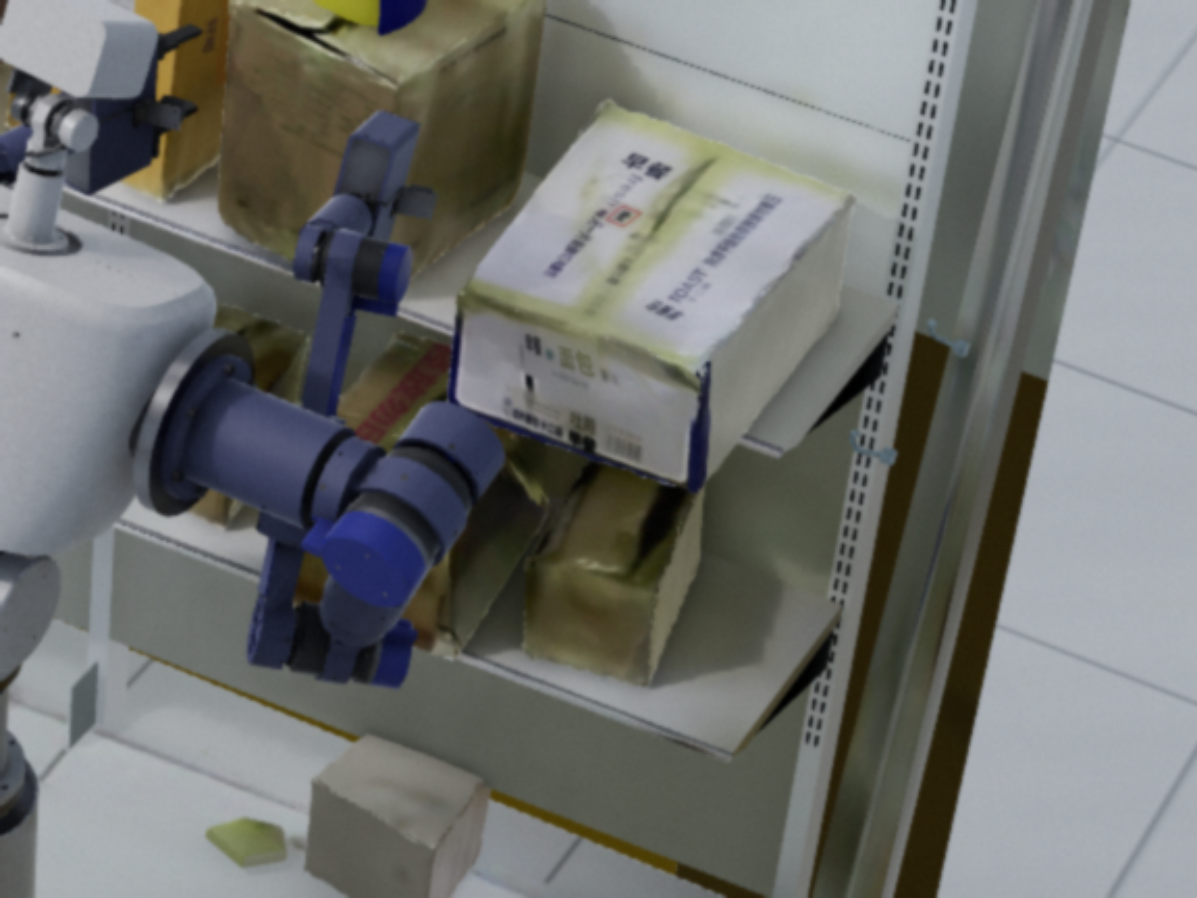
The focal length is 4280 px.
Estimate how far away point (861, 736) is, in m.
4.603
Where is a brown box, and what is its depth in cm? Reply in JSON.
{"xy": [645, 556], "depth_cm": 450.6}
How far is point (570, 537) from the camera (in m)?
4.517
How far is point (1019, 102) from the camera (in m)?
4.264
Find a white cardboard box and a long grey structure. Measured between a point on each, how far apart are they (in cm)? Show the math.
White cardboard box: at (564, 337), depth ≈ 407.7 cm
Long grey structure: at (950, 395), depth ≈ 441.2 cm
Gap in the image plane ≈ 38.3 cm
Depth gap = 441.2 - 407.7 = 33.5 cm
Total distance = √(gap in the image plane² + depth gap²) = √(38.3² + 33.5²) = 50.9 cm
